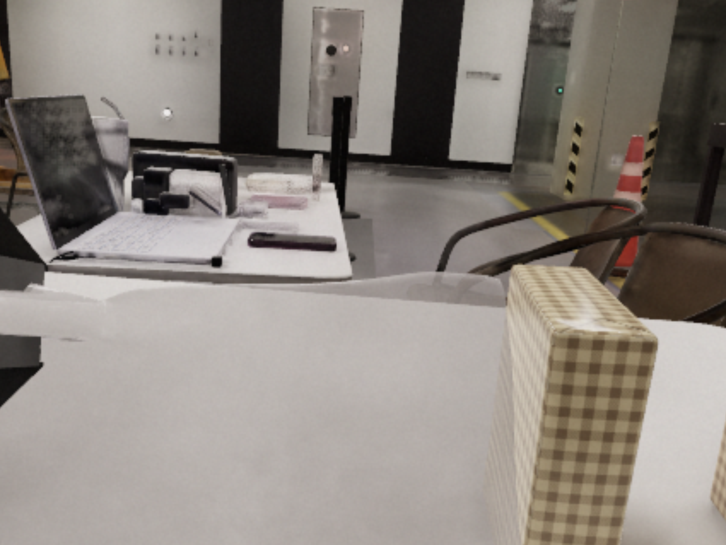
Which is nearer in depth, the spot at pixel 658,386 or the spot at pixel 21,134? -> the spot at pixel 658,386
Can you see whether the laptop at 99,233 or the spot at pixel 684,352 is farther from the camera? -> the laptop at 99,233
Is it the case that the spot at pixel 644,354 lies farther from the camera than the spot at pixel 200,171? Return a boolean. -> false
For the spot at pixel 680,275 and the spot at pixel 281,238, which is farther from the camera? -> the spot at pixel 680,275
